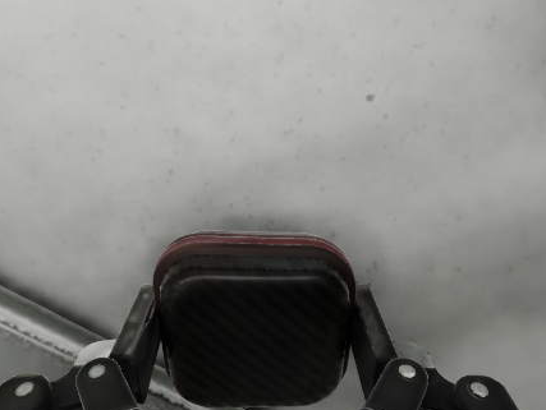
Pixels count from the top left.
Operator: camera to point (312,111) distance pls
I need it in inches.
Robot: 5.7 inches
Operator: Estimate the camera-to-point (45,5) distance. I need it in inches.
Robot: 5.0 inches
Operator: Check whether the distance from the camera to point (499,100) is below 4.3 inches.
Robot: No
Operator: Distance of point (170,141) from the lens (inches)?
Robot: 5.8 inches
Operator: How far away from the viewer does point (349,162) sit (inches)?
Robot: 6.1 inches
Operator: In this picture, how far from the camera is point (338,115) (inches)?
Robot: 5.7 inches
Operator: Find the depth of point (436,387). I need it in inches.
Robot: 4.7 inches
